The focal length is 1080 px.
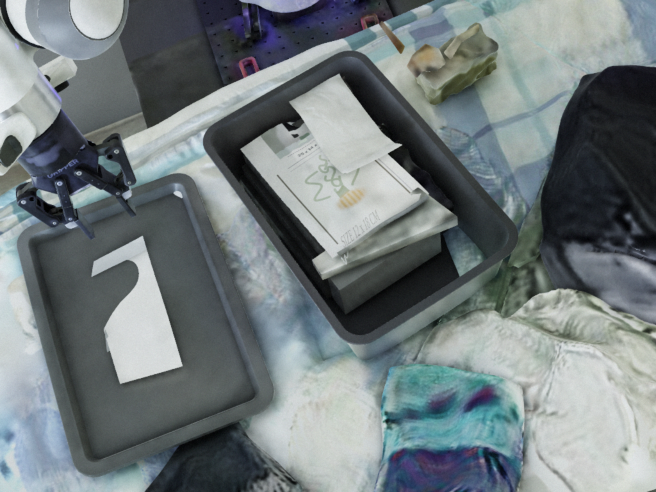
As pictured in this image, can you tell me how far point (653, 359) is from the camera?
118.4 cm

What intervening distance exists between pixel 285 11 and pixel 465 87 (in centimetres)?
43.9

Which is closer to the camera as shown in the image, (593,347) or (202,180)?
(593,347)

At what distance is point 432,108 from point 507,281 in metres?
0.29

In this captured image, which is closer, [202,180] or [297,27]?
[202,180]

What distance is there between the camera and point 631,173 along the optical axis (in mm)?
1232

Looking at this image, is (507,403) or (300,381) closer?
(507,403)

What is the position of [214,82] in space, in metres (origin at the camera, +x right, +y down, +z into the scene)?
(-0.190, -0.273, 1.801)

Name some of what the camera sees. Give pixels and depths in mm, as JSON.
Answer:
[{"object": "white card", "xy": [150, 337], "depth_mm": 1349}, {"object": "white printed packet", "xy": [320, 188], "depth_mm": 1358}, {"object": "thin black slabs", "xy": [309, 249], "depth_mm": 1350}, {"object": "dark grey box", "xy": [386, 320], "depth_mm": 1352}]

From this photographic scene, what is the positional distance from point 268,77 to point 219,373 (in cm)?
45.1

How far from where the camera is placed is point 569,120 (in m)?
1.30

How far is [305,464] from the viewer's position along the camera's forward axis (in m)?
1.26

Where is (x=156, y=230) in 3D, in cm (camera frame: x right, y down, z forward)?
(-22.9, -2.1, 143.8)

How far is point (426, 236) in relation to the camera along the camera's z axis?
4.298 feet

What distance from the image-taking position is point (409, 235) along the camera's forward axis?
4.256 ft

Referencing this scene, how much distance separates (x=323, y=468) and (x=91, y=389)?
30.7cm

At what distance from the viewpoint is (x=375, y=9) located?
1.82m

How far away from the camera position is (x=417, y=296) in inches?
53.69
